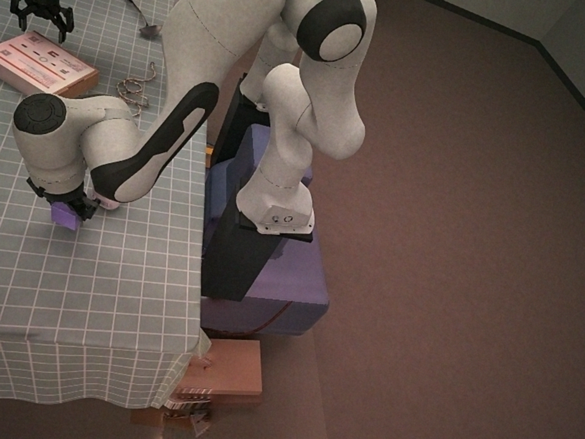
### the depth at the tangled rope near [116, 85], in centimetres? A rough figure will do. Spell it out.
One hundred twenty-eight centimetres

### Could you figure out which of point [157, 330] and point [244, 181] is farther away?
Point [244, 181]

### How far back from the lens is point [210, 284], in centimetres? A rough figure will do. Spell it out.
One hundred thirty-nine centimetres

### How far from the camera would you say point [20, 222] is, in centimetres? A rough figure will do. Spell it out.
Ninety-three centimetres

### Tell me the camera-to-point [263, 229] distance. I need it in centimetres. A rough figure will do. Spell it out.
One hundred sixteen centimetres

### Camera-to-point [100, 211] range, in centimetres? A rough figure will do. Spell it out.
One hundred two centimetres

